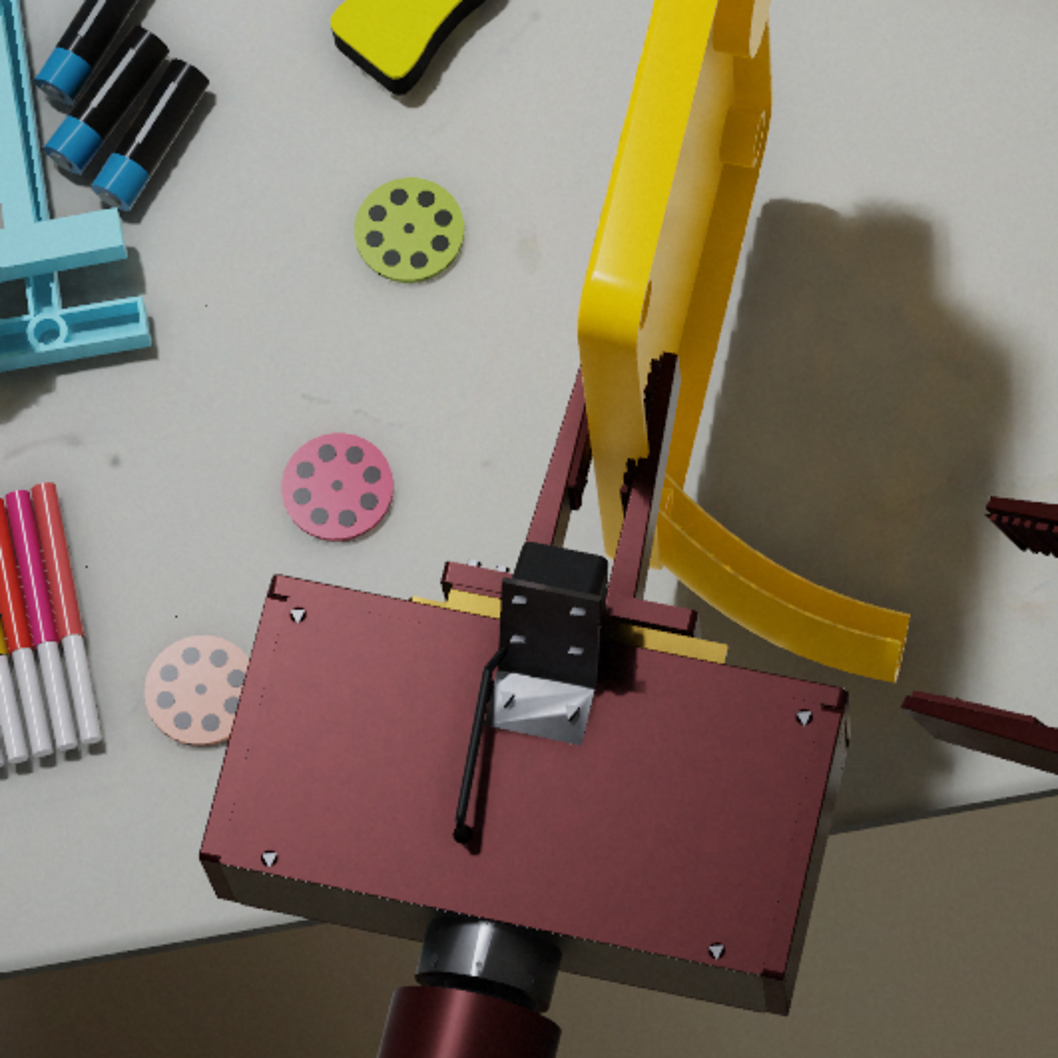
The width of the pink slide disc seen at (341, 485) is 0.1 feet.
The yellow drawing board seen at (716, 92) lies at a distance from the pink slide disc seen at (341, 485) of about 0.6 feet.
